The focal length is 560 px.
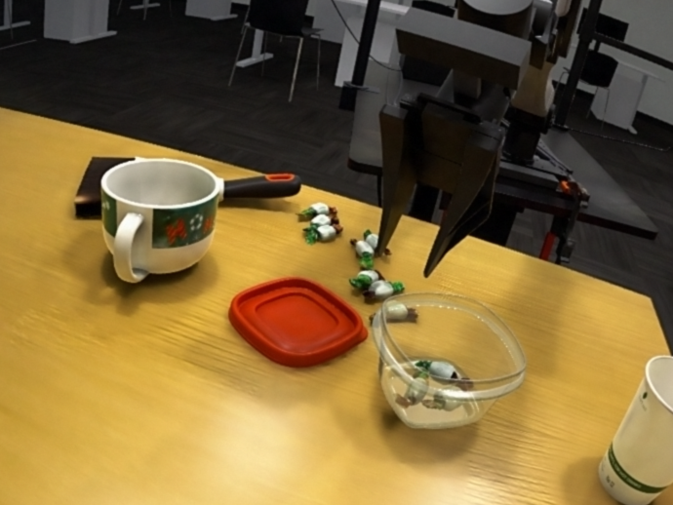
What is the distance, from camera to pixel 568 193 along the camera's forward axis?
37.68 inches

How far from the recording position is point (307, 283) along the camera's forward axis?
0.575 meters

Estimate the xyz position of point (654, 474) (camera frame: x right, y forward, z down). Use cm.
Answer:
(25.1, 36.7, 16.9)

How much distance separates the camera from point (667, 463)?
0.358m

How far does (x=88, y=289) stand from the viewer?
0.510 meters

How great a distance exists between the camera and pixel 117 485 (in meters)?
0.333

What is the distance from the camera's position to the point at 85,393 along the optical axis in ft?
1.302

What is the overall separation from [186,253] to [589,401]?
0.424 metres

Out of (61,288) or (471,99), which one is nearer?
(471,99)

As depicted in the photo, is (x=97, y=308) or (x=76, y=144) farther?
(x=76, y=144)

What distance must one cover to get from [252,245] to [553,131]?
1.102 m

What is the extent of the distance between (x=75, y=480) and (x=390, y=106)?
34.2 centimetres

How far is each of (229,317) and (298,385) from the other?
10.1 cm

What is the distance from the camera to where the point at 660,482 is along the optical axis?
370 millimetres

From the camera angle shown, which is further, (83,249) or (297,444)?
(83,249)

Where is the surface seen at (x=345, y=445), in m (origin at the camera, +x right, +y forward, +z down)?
(0.007, 0.409, 0.146)

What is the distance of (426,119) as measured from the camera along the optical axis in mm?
396
